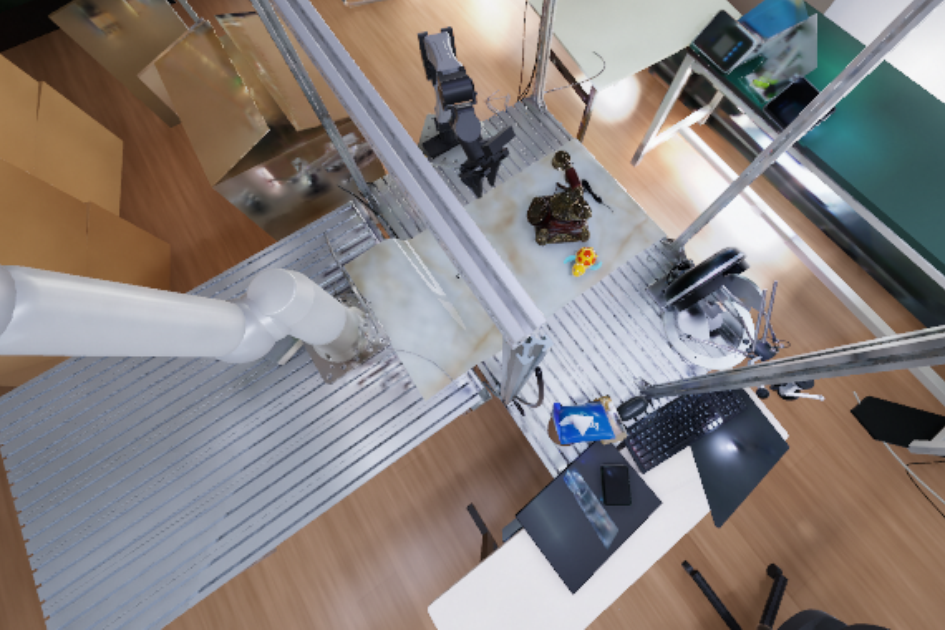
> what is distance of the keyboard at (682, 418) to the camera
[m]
about 1.102 m
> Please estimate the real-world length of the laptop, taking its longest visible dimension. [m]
about 0.339 m
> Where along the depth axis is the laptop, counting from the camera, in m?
about 1.016 m
